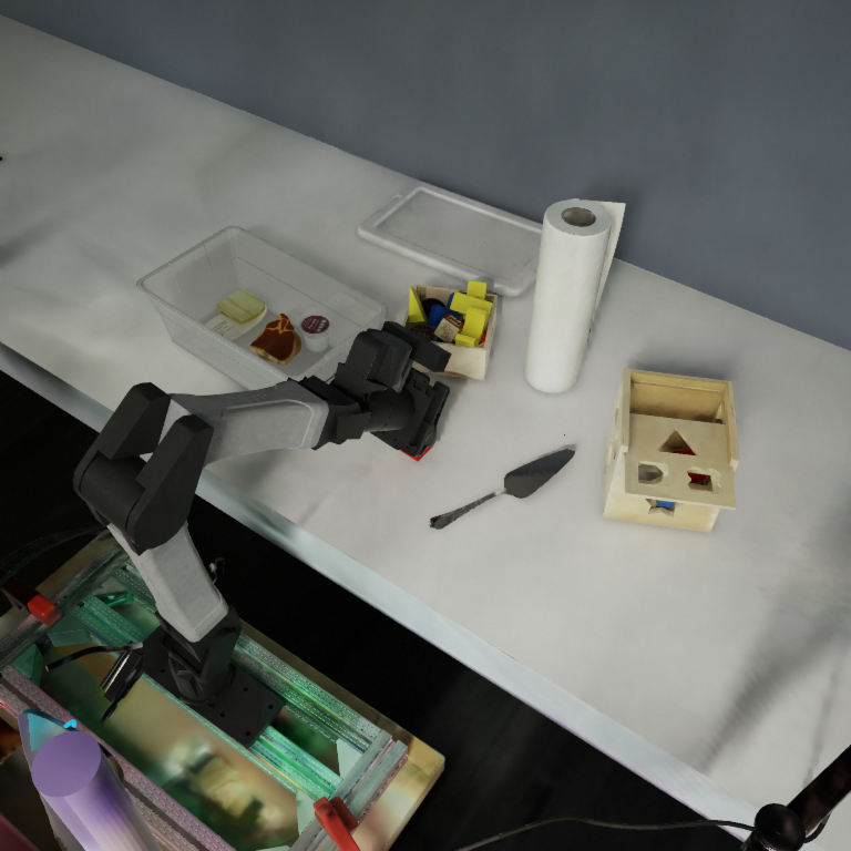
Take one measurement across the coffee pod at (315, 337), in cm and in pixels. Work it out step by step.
True size ≈ 6.1 cm
Opposite edges: (315, 313), (315, 353)
Apparent size = 353 - 313 = 40 px
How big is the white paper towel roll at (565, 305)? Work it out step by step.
True size ≈ 29.0 cm
Opposite edges: (548, 392), (587, 199)
Apparent size = sqrt((587 - 548)^2 + (392 - 199)^2) = 197 px
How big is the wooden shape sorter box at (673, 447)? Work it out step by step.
True size ≈ 19.6 cm
Opposite edges: (664, 526), (682, 375)
Apparent size = sqrt((682 - 664)^2 + (526 - 375)^2) = 152 px
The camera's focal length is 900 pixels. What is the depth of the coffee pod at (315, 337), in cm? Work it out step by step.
Depth = focal length * true size / apparent size = 900 * 6.1 / 40 = 137.2 cm
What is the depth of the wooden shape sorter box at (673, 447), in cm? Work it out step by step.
Depth = focal length * true size / apparent size = 900 * 19.6 / 152 = 116.1 cm
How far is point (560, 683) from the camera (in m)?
1.02
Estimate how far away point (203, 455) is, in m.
0.81
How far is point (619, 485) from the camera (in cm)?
112.9
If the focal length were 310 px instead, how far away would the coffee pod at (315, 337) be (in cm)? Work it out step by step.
Depth = focal length * true size / apparent size = 310 * 6.1 / 40 = 47.3 cm
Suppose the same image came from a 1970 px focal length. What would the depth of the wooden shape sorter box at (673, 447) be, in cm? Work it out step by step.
Depth = focal length * true size / apparent size = 1970 * 19.6 / 152 = 254.0 cm
